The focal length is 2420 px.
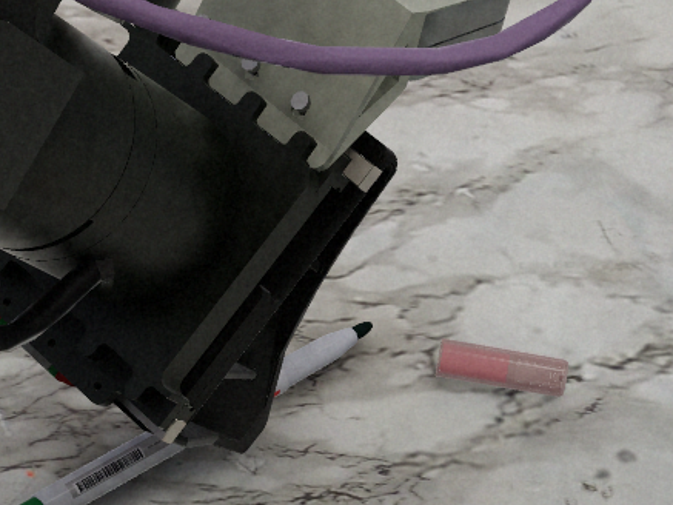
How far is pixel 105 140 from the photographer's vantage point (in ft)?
1.904

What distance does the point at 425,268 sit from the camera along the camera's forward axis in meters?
0.813

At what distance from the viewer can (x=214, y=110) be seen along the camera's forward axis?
65.1 centimetres

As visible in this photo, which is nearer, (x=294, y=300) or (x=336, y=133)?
(x=336, y=133)

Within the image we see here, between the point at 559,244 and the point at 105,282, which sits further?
the point at 559,244

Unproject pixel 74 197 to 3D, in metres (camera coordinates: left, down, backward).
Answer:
(0.063, -0.013, -0.580)

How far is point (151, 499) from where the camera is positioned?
28.59 inches

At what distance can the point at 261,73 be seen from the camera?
64.9 cm

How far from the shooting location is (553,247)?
2.717 ft

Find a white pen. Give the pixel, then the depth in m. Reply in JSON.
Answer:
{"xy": [130, 467], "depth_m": 0.722}

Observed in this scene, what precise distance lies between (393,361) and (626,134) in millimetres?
152

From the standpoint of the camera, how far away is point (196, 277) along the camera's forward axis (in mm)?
638

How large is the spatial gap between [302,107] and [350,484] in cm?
15.0

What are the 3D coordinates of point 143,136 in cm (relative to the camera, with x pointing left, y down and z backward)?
(4.7, -2.9, -59.6)

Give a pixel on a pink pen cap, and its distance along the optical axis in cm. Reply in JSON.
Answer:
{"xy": [553, 368], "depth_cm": 76.7}

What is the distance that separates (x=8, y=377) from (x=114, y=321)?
12.0 centimetres

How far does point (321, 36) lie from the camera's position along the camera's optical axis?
0.636 m

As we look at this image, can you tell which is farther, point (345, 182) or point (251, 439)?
point (251, 439)

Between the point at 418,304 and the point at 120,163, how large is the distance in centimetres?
23.0
